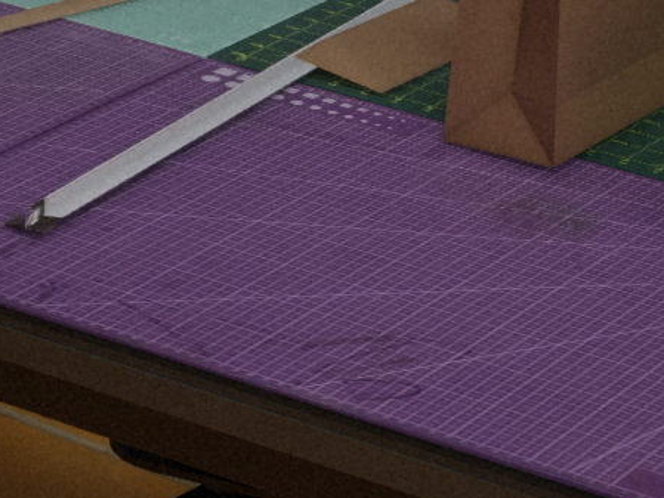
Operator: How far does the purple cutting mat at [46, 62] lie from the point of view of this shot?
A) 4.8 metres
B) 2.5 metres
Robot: B
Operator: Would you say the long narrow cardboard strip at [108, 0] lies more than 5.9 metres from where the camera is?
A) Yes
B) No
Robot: B
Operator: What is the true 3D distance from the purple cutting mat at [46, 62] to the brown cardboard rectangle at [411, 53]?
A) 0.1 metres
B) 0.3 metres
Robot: B
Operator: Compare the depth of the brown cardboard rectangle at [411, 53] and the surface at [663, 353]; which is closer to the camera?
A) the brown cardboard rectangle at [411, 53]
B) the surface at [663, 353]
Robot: B
